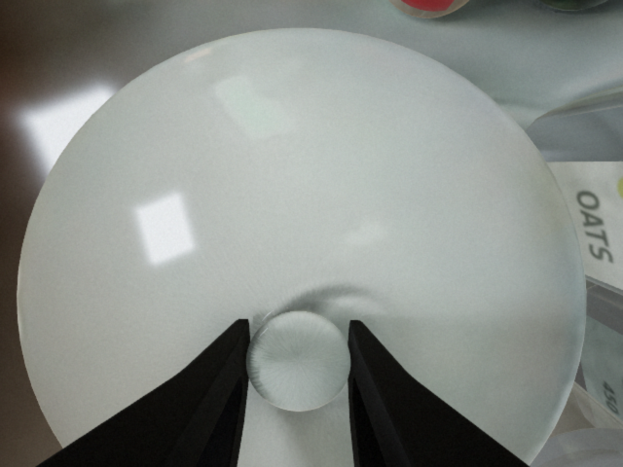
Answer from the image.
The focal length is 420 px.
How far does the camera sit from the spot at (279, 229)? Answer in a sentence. The spot at (279, 229) has a depth from the camera of 11.3 centimetres.
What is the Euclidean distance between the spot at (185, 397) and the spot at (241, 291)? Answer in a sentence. A straight line from the spot at (185, 397) to the spot at (241, 291) would be 4.8 centimetres long.
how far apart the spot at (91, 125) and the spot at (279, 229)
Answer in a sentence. The estimated distance from the spot at (279, 229) to the spot at (91, 125) is 6.1 centimetres.
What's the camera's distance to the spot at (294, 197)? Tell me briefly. The depth of the spot at (294, 197) is 11.3 centimetres.
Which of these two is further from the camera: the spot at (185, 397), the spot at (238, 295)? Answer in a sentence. Between the spot at (185, 397) and the spot at (238, 295), the object deeper in the scene is the spot at (238, 295).
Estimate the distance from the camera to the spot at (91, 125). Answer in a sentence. The distance between the lens and the spot at (91, 125) is 11.8 centimetres.
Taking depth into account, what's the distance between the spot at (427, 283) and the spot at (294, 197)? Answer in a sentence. Measured in 3D, the distance from the spot at (427, 283) to the spot at (294, 197) is 4.4 centimetres.
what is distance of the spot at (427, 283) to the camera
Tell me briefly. The spot at (427, 283) sits 11.6 centimetres from the camera.
